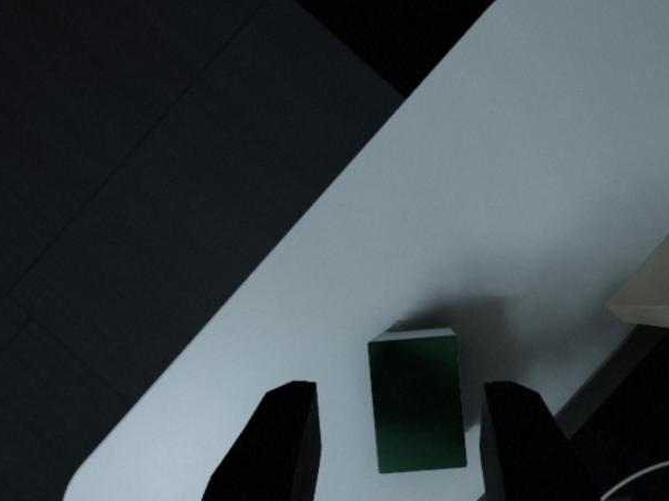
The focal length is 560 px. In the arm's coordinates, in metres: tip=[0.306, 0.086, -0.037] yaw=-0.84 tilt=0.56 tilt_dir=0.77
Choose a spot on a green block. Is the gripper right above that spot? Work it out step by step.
Green block: pixel (408, 418)
Spot straight below the gripper: (408, 409)
Gap right in the picture ~ 0.000 m
Gap up in the picture ~ -0.003 m
Picture right, in the arm's axes = (cos(yaw), sin(yaw)) = (cos(-0.84), sin(-0.84)) = (0.667, -0.745)
Picture up, in the arm's axes = (-sin(yaw), cos(yaw)) = (0.745, 0.667)
Move = gap right * picture right + gap up * picture up = 0.000 * (0.667, -0.745) + (-0.003) * (0.745, 0.667) = (-0.002, -0.002) m
Target = tip + move = (0.306, 0.086) + (-0.002, -0.002) = (0.304, 0.084) m
Distance to move = sqrt((-0.002)**2 + (-0.002)**2) = 0.003 m
Lined up (within 0.02 m)? 0.003 < 0.02, so yes
